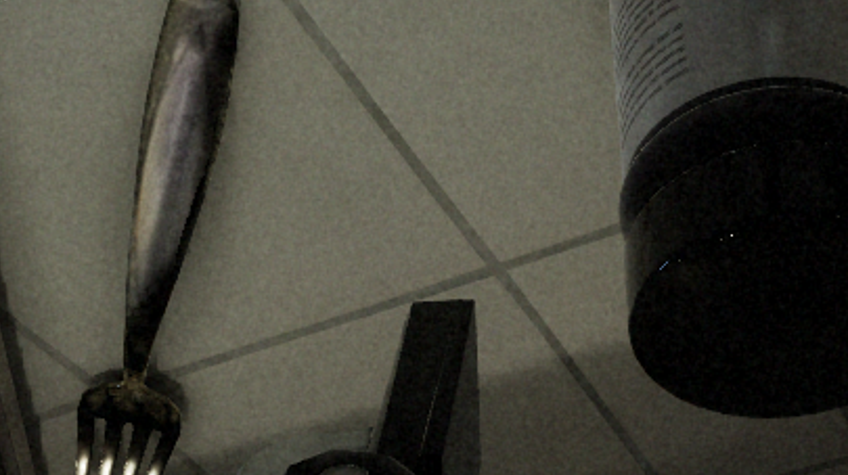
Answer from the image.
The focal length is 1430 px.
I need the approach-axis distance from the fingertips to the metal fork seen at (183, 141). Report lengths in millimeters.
125
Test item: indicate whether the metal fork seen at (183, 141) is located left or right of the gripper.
left
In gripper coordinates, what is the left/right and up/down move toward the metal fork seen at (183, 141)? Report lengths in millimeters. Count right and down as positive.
[-107, 13]
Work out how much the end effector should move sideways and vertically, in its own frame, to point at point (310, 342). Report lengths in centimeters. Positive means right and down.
[-9.1, 7.6]
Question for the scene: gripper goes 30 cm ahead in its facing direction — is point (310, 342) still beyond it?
Nope
